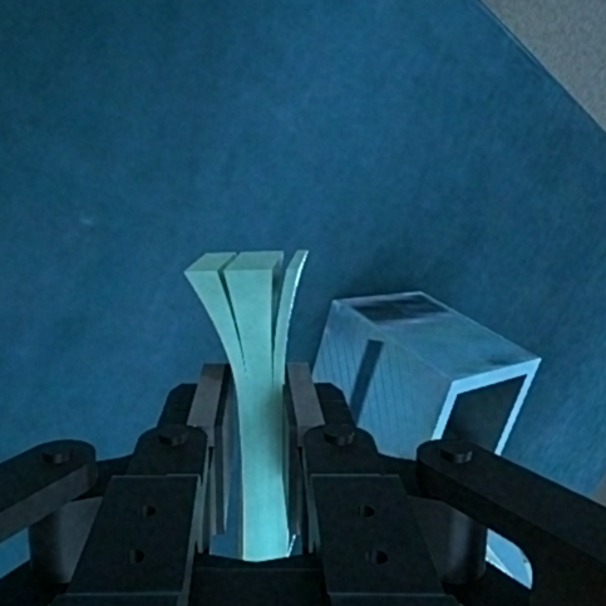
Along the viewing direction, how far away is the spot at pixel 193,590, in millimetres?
about 78 millimetres
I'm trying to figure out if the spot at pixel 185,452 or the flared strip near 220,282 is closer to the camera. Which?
the spot at pixel 185,452
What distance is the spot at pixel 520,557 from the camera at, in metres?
about 0.359 metres
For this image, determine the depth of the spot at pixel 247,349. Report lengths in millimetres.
about 138 millimetres
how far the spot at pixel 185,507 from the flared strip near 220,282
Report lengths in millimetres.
about 60 millimetres
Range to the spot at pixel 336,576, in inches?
about 2.8 inches
